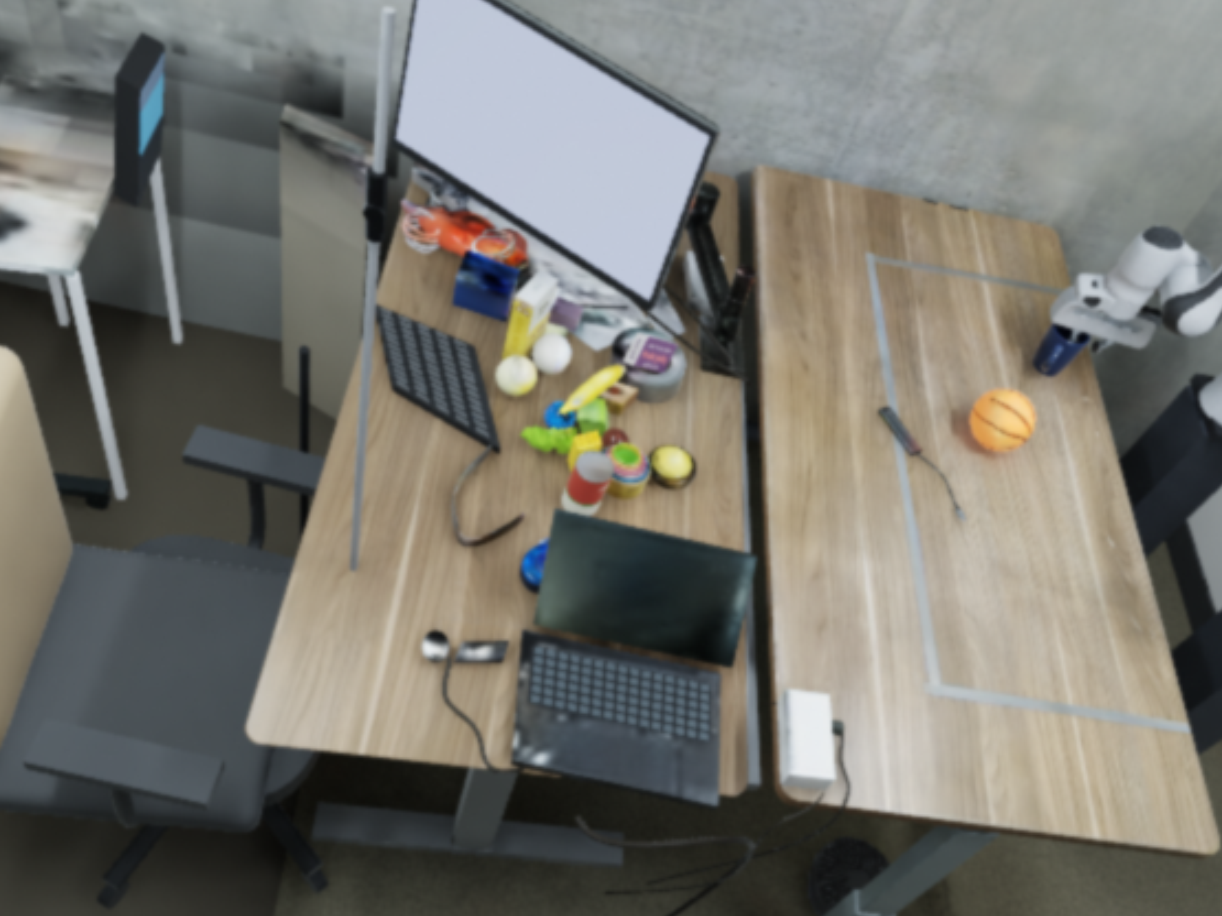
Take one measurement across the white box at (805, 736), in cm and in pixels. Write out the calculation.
True size ≈ 14.4 cm
Opposite edges: (804, 691), (808, 787)
Apparent size = √((808 − 804)² + (787 − 691)²) = 96 px
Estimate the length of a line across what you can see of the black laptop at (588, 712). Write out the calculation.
True size ≈ 31.9 cm
Opposite edges: (515, 696), (719, 742)
Apparent size = √((719 − 515)² + (742 − 696)²) = 209 px
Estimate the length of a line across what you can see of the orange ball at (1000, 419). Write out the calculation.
True size ≈ 11.8 cm
Opposite edges: (970, 419), (1036, 419)
Apparent size = 1036 − 970 = 66 px
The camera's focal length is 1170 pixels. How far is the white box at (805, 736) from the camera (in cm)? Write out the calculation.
Depth = focal length × true size ÷ apparent size = 1170 × 14.4 ÷ 96 = 175.5 cm
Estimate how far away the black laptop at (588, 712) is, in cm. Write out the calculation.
Depth = focal length × true size ÷ apparent size = 1170 × 31.9 ÷ 209 = 178.6 cm
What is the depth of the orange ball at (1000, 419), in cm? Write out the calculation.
Depth = focal length × true size ÷ apparent size = 1170 × 11.8 ÷ 66 = 209.2 cm
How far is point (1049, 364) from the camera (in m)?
2.336
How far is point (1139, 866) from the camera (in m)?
2.807
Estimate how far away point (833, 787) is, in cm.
175.5
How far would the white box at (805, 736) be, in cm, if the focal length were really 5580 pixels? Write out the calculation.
Depth = focal length × true size ÷ apparent size = 5580 × 14.4 ÷ 96 = 837.0 cm
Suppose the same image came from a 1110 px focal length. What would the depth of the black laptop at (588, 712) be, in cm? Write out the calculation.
Depth = focal length × true size ÷ apparent size = 1110 × 31.9 ÷ 209 = 169.4 cm
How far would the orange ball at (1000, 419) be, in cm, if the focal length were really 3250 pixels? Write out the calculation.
Depth = focal length × true size ÷ apparent size = 3250 × 11.8 ÷ 66 = 581.1 cm
